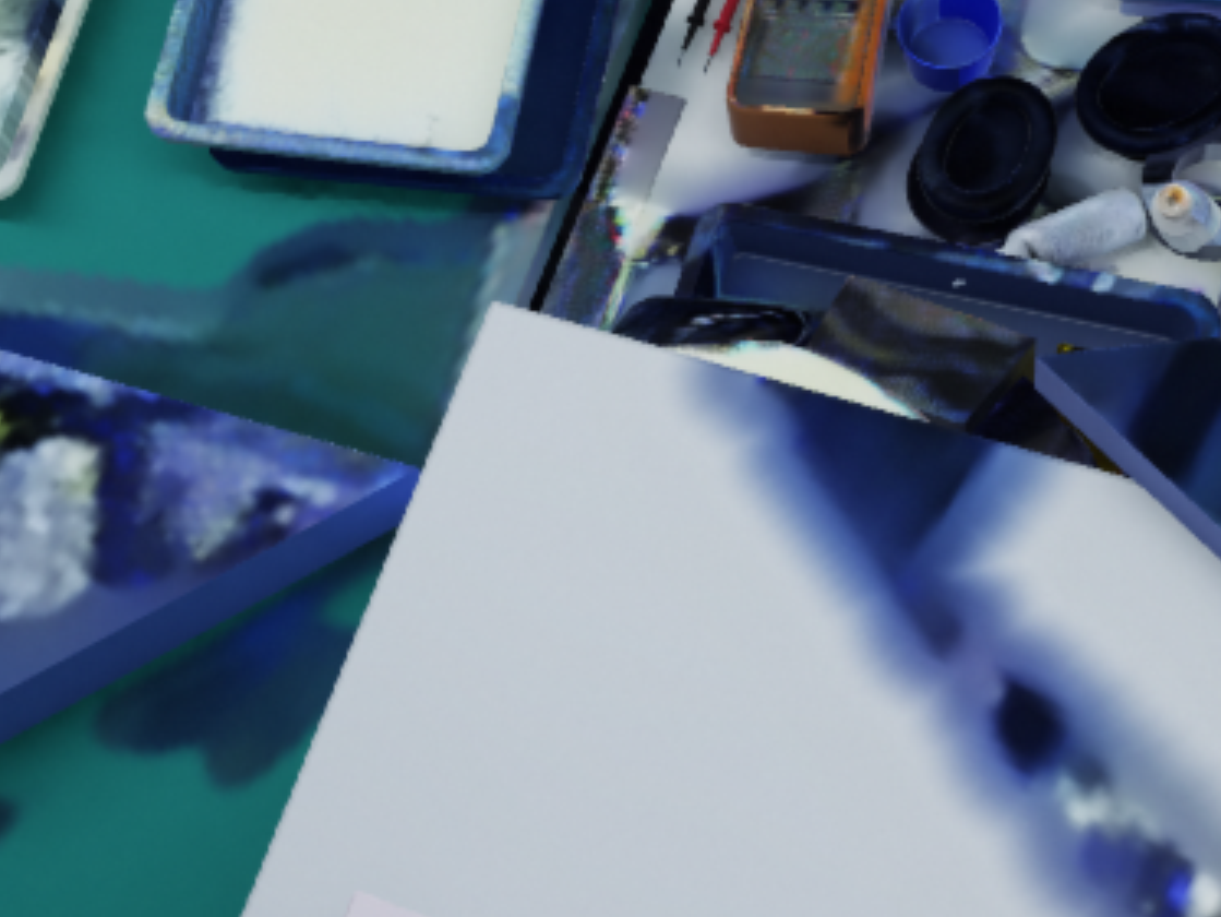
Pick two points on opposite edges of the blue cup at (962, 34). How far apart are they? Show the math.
Physical size ≈ 6.5 cm
Edges: (896, 34), (1000, 34)
Apparent size = 1000 − 896 = 104 px
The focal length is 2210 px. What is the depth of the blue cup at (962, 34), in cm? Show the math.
Distance = focal length × physical size / apparent size = 2210 × 6.5 / 104 = 138.1 cm
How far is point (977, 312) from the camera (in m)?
1.373
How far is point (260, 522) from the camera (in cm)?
139.0
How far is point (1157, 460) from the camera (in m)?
1.082
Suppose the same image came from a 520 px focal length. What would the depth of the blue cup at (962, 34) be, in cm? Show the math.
Distance = focal length × physical size / apparent size = 520 × 6.5 / 104 = 32.5 cm
